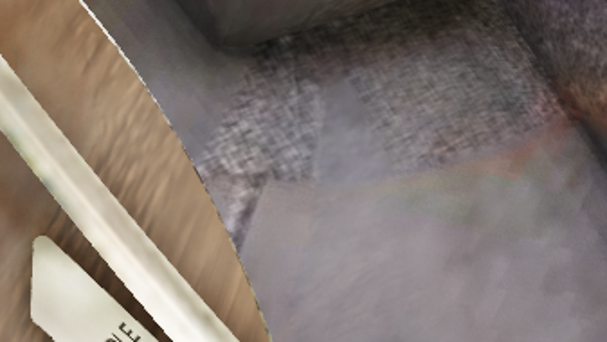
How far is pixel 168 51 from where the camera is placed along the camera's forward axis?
1.135 m

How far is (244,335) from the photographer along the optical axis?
1.068 feet

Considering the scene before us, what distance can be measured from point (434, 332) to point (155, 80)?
1.416 feet

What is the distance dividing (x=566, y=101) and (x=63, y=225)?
1097 millimetres

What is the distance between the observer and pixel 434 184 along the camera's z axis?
1164 millimetres

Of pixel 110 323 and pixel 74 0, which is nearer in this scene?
pixel 110 323

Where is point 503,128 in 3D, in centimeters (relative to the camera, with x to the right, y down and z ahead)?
(25.5, -5.4, 123.4)

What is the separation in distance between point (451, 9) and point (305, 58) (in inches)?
9.45

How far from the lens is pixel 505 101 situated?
4.123 feet

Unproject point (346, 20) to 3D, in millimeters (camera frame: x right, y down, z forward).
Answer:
(55, -192, 1230)

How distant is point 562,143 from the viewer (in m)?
1.271

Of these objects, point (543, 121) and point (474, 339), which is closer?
point (474, 339)

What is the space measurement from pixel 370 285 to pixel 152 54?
37.0 cm

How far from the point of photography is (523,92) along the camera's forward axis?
128.2cm

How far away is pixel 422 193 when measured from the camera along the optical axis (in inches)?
45.39

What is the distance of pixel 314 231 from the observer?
1090mm

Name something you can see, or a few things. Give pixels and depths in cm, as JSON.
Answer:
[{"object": "flat white slab", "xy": [90, 321], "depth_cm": 30.6}]

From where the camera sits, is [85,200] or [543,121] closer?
[85,200]
